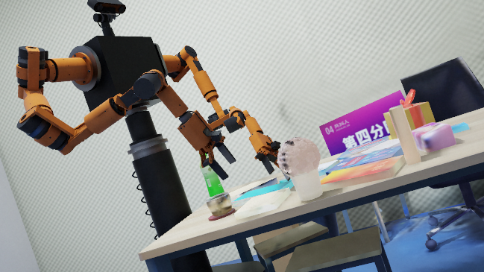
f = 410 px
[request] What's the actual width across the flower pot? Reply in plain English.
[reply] It measures about 98 millimetres.
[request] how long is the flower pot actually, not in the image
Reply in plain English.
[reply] My estimate is 174 millimetres.
